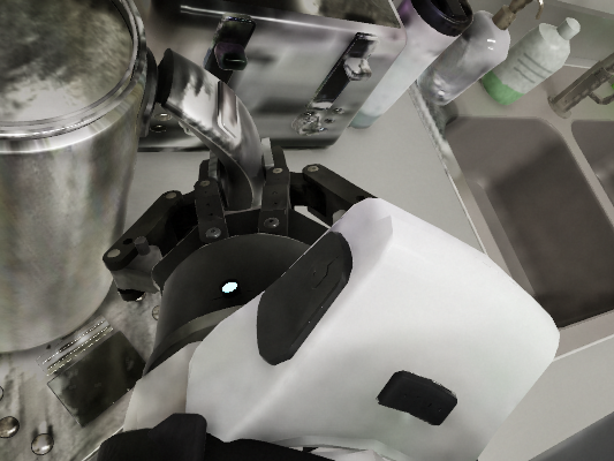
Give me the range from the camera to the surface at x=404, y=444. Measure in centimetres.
11.9
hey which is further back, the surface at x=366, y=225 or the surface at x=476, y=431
surface at x=476, y=431
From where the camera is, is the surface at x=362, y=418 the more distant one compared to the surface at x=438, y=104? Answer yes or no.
No
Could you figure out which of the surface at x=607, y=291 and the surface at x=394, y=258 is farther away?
surface at x=607, y=291
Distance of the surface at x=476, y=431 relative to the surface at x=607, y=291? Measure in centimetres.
84.9
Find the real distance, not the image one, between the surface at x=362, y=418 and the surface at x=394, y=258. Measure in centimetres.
3.8
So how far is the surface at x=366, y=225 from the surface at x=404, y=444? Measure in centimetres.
5.4
